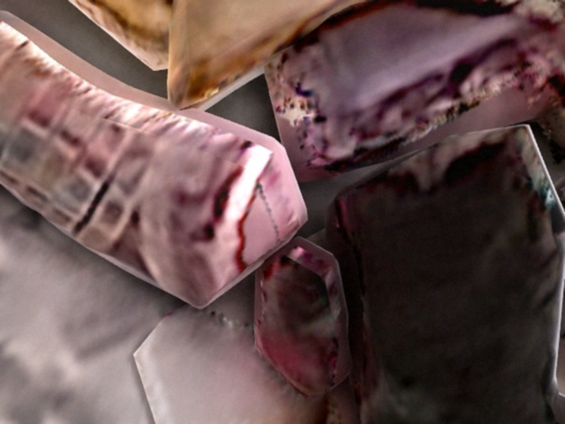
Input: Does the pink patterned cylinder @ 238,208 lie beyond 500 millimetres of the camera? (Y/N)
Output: N.
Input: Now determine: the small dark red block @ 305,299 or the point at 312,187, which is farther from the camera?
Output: The point at 312,187.
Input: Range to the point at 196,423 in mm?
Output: 208 millimetres.
